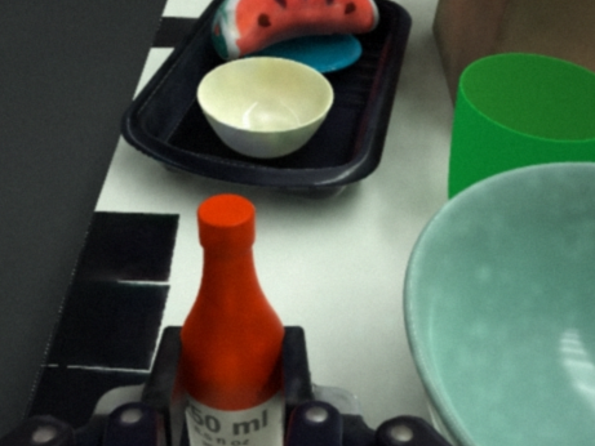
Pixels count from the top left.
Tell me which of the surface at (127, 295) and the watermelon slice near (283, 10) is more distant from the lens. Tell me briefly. Probably the watermelon slice near (283, 10).
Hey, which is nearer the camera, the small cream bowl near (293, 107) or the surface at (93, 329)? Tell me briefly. The surface at (93, 329), by the look of it.
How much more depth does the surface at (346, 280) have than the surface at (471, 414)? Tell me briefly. The surface at (346, 280) is 70 mm farther back.
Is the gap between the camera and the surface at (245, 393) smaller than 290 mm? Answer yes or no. yes
